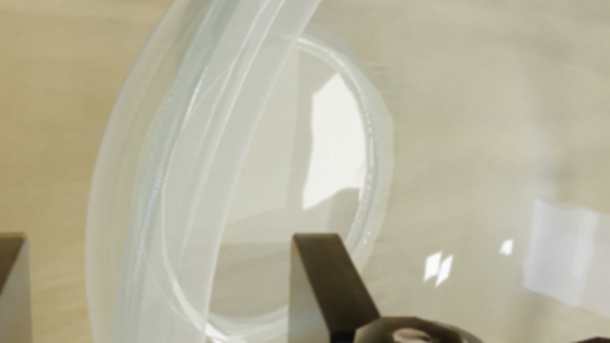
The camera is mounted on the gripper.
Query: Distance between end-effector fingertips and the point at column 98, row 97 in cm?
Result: 6.4
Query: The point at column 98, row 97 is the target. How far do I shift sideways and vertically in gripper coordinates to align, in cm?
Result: left 1.3, up 1.9
